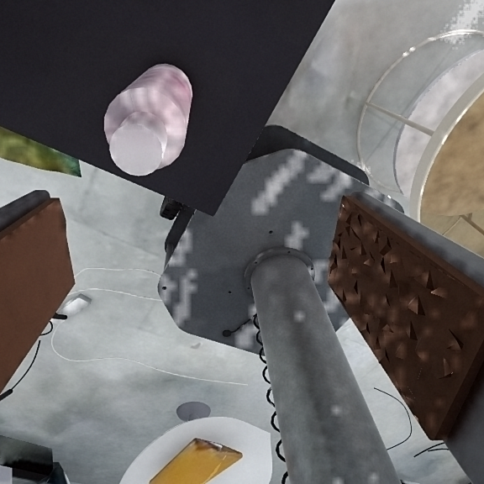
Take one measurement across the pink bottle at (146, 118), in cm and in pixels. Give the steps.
Actual span ≈ 3.8 cm
Edge pixels: (106, 112), (187, 125)
Span in the image = √((187 - 106)² + (125 - 112)²) = 82 px
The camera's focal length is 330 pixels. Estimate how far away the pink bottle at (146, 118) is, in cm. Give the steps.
Depth = focal length · actual span / span in the image = 330 · 3.8 / 82 = 15.3 cm
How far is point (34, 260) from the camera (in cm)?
6.8
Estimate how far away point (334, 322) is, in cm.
101.7
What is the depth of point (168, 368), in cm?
168.2
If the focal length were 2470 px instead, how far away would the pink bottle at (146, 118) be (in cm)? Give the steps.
Depth = focal length · actual span / span in the image = 2470 · 3.8 / 82 = 114.5 cm
